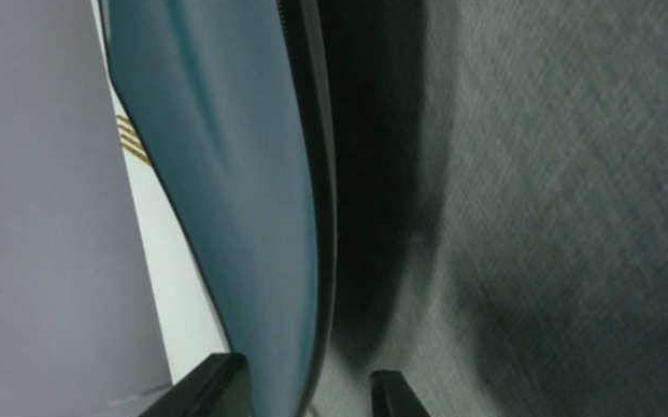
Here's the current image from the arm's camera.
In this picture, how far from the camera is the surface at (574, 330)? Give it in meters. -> 0.112 m.
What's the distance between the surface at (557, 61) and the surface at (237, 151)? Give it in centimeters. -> 13.0 cm.
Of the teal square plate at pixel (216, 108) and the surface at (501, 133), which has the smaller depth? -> The surface at (501, 133).
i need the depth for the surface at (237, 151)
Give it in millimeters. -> 219 mm.
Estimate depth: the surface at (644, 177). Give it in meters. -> 0.090 m.
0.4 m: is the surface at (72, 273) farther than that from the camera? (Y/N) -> Y.
